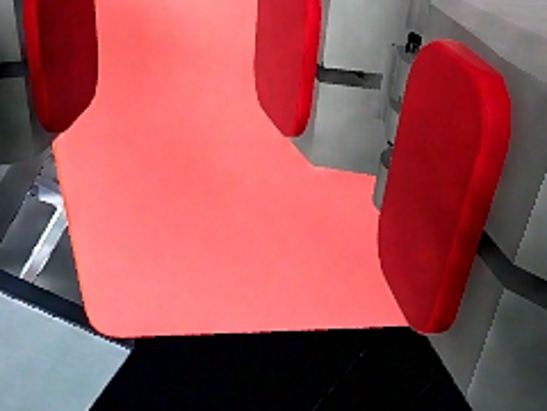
> Range to the spot at <450, 382>? I need it in inches. Just the number.
34.8
> Check which of the spot at <172, 302> and the spot at <320, 1> is farther from the camera.
spot at <172, 302>
> is the spot at <260, 122> nearer to camera compared to the spot at <188, 391>
yes
> How much distance lies between the spot at <260, 122> and the spot at <172, 302>, point to point? I need it in inches. Just the number.
3.4
> Camera distance of the spot at <365, 250>? I need it in inches. Just the number.
9.9
> I'd like the distance from the camera to the spot at <254, 293>. I need it in inches. Just the number.
10.1
